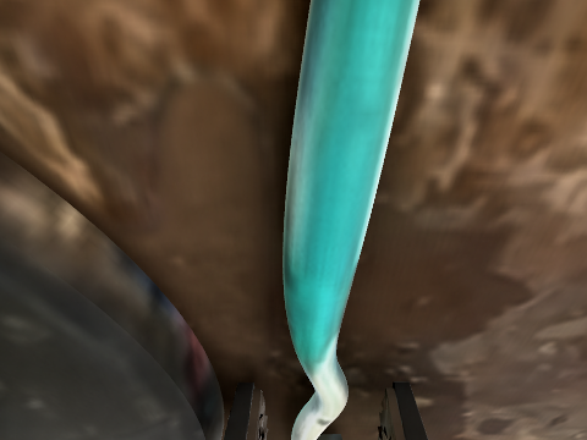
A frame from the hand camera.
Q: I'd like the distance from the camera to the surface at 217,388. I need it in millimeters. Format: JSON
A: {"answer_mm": 106}
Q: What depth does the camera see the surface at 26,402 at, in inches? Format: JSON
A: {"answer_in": 3}
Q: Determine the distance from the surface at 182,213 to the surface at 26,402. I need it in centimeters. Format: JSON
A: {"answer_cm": 5}
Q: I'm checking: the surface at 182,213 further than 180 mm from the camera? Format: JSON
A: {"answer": false}
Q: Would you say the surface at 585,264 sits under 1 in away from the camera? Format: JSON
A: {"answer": false}
